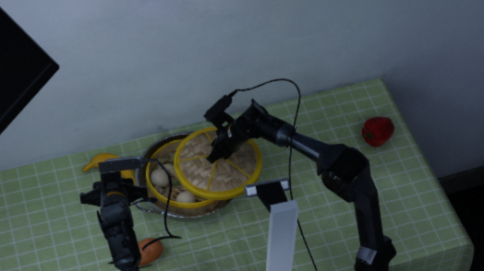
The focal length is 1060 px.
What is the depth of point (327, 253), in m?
2.70
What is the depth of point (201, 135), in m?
2.70
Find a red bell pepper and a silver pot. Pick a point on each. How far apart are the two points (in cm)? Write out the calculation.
Red bell pepper: pixel (371, 135), depth ≈ 287.1 cm
Silver pot: pixel (205, 216), depth ≈ 269.7 cm
Gap across the image ≈ 49.1 cm
Depth gap = 287.1 − 269.7 = 17.4 cm
Total distance = √(gap across the image² + depth gap²) = √(49.1² + 17.4²) = 52.1 cm
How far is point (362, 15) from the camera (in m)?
2.83
